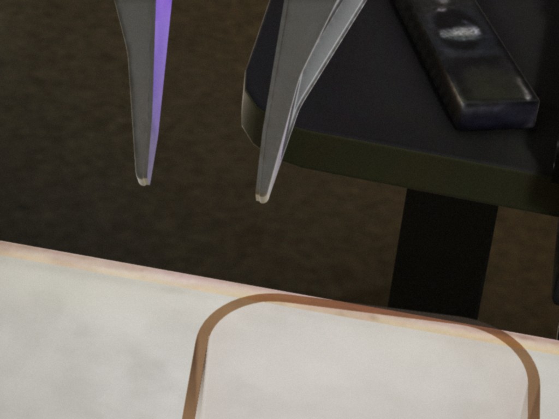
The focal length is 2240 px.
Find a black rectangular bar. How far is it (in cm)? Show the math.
Location: (482, 93)
Opposite edges: (432, 79), (503, 43)
Size in the image = √((503 − 432)² + (79 − 43)²) = 80 px
Physical size ≈ 3.8 cm
Depth = focal length × physical size ÷ size in the image = 2240 × 3.8 ÷ 80 = 106.4 cm
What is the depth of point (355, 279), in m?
2.008
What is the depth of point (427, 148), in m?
1.024
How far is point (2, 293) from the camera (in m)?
0.882
